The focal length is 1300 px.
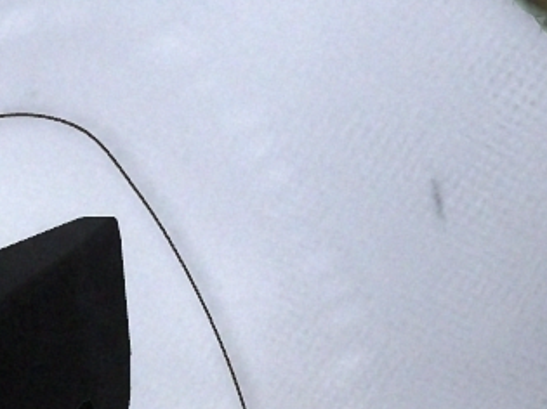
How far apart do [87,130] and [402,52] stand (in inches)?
1.70

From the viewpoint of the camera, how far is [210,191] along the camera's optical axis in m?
0.18

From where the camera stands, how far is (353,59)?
0.559ft

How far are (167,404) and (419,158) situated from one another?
0.171 ft

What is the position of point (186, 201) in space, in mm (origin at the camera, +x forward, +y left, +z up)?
(178, 12, 0)

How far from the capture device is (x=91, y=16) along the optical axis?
6.69 inches

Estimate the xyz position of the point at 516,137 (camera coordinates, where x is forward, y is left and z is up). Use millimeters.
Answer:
(173, -32, 9)

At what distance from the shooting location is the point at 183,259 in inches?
7.15

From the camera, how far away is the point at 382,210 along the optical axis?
178 millimetres

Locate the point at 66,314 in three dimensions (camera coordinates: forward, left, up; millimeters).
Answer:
(74, 12, -6)

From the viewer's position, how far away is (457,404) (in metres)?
0.19

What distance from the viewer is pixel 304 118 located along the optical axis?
173mm

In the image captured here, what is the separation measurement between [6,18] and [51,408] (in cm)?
10.8

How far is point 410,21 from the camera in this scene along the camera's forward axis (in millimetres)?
168

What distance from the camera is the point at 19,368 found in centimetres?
6.5
